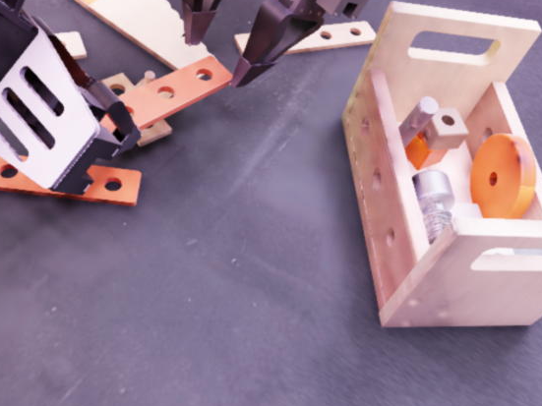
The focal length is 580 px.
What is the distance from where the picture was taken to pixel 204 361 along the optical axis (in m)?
0.38

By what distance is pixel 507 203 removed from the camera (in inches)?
17.13

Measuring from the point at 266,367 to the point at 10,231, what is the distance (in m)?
0.20

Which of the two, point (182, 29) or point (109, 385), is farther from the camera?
point (182, 29)

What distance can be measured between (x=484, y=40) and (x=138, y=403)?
0.53 m

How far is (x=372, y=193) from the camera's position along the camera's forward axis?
0.45 metres

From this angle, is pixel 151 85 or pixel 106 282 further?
pixel 151 85

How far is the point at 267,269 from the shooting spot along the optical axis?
0.43 metres

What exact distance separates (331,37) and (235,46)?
0.10 m

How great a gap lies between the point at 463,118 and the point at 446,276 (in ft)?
0.72

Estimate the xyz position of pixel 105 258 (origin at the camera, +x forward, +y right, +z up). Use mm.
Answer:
(409, -114, -38)

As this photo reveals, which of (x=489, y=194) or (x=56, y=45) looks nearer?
(x=56, y=45)

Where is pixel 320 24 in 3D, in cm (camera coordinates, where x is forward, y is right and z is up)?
(41.8, 3.6, 12.7)

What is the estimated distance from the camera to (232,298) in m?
0.41

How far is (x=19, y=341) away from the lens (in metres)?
0.37

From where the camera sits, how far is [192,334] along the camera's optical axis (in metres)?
0.39

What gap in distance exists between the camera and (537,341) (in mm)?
434
